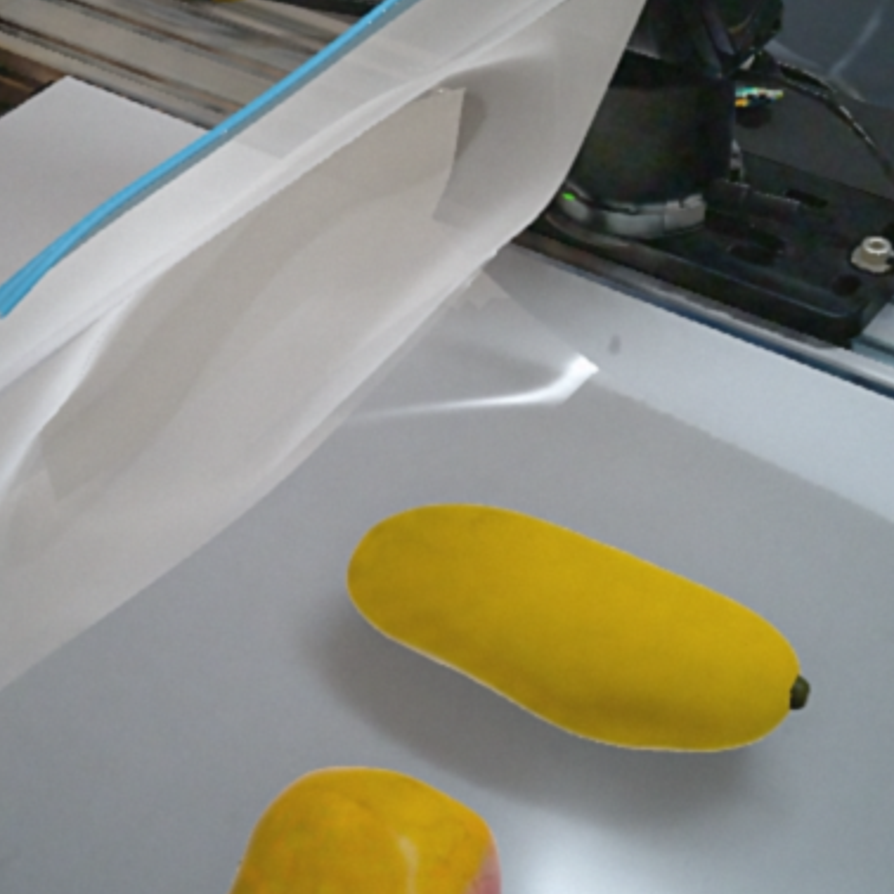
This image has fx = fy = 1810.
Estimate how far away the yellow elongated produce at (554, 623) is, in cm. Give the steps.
Actual size ≈ 12.3 cm
Edges: (360, 539), (782, 722)
Size in the image = √((782 − 360)² + (722 − 539)²) = 460 px
Distance = focal length × actual size ÷ size in the image = 1810 × 12.3 ÷ 460 = 48.4 cm
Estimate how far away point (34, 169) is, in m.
0.696
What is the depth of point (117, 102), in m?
0.730
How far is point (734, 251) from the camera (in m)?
0.621
